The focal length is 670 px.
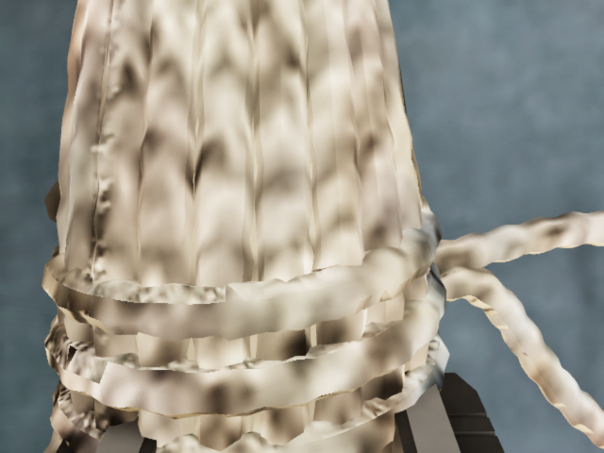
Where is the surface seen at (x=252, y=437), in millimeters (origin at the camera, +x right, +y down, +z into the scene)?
(-6, 25, 80)

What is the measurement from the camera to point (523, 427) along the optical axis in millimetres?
178

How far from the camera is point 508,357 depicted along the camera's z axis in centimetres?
17.7

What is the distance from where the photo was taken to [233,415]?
0.079 m

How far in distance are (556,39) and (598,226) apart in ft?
0.209

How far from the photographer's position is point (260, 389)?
0.077 m

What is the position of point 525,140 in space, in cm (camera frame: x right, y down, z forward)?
(5.7, -2.2, 17.2)

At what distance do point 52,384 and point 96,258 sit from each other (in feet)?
0.363

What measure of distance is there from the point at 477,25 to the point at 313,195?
108 millimetres

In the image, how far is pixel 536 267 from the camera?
175 mm

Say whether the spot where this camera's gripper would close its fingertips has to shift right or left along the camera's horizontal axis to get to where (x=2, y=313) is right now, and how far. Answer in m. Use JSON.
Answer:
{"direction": "left", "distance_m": 0.075}

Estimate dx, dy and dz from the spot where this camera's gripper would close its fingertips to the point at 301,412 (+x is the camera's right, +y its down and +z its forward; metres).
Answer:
(0.003, -0.007, -0.023)

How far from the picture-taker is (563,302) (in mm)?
176

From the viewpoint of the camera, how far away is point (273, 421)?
80 mm

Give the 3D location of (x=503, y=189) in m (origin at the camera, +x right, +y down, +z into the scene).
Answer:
(0.052, -0.010, 0.173)

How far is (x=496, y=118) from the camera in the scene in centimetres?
17.2

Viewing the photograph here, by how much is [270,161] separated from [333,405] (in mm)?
31

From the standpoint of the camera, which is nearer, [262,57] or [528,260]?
[262,57]

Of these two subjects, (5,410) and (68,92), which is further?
(5,410)

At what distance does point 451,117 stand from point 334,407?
0.355 ft

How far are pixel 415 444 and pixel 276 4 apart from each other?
0.054 meters

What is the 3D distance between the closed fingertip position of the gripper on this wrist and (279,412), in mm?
25

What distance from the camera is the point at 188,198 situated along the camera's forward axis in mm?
80

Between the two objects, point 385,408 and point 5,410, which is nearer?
point 385,408

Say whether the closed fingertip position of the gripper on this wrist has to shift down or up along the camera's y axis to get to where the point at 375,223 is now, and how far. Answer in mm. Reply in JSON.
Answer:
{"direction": "up", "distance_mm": 29}
